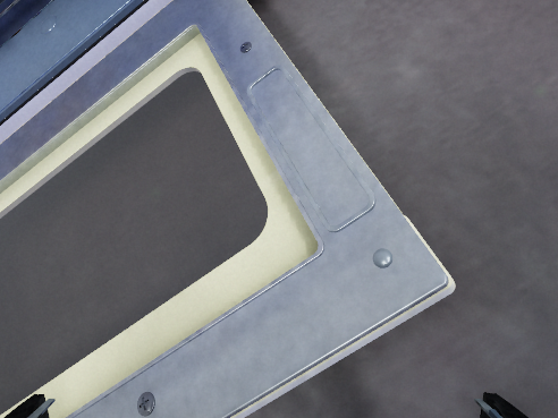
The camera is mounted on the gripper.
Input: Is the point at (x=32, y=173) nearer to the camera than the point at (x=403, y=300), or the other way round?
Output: The point at (x=403, y=300)
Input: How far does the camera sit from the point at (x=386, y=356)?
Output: 16.0 centimetres
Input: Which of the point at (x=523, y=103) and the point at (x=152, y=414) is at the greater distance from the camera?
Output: The point at (x=523, y=103)
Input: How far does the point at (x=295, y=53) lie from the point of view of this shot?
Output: 21.3 centimetres
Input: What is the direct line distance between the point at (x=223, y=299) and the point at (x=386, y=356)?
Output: 6.0 centimetres
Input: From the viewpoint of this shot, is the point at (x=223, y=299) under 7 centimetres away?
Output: No
